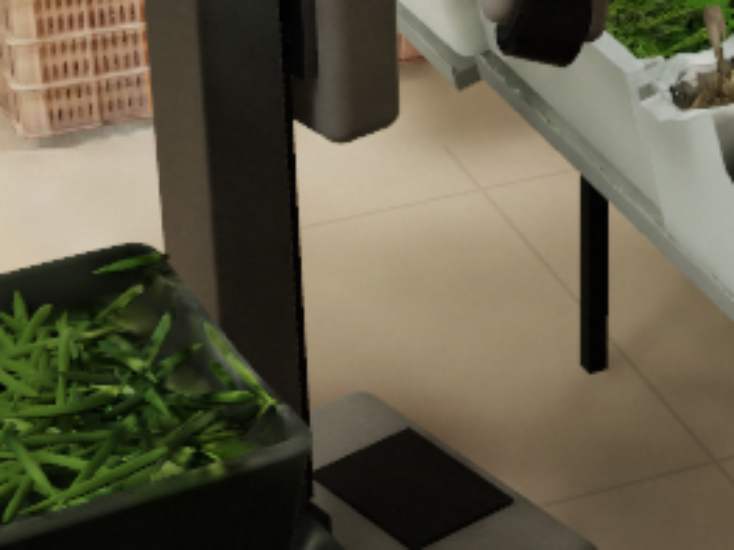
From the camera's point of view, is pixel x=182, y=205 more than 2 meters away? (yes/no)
yes
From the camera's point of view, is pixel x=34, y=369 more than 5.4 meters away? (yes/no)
no
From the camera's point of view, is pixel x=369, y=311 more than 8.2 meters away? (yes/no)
no
